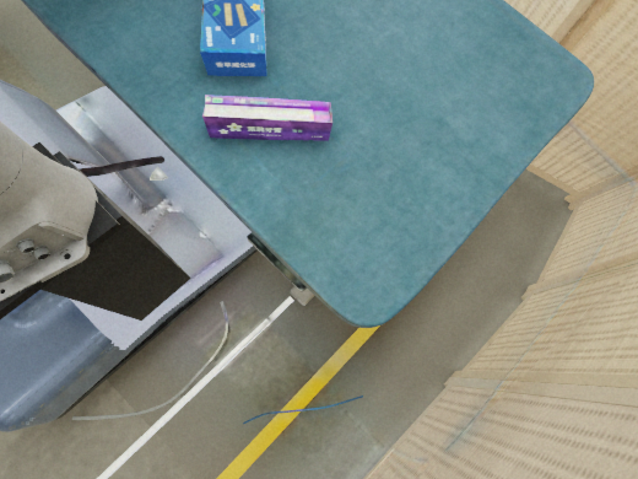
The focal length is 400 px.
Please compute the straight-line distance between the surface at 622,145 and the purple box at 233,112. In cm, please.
Approximately 127.6 cm.
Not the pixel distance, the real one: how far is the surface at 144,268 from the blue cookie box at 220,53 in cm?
Approximately 41.1 cm.
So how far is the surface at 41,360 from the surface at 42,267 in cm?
Approximately 51.8 cm.
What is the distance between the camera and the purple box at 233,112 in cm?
Approximately 59.9 cm.
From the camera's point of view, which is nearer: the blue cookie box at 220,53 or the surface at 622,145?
The blue cookie box at 220,53.
